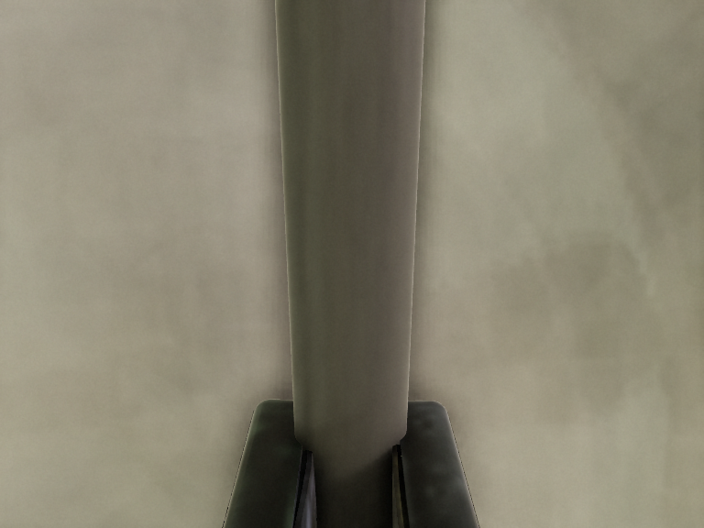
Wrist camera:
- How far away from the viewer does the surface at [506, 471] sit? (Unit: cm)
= 9.6
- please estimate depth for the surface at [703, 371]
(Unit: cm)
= 8.5
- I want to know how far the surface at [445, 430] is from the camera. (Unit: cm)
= 7.3
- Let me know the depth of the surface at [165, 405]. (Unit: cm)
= 9.0
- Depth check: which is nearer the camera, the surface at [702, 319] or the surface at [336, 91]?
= surface at [336, 91]
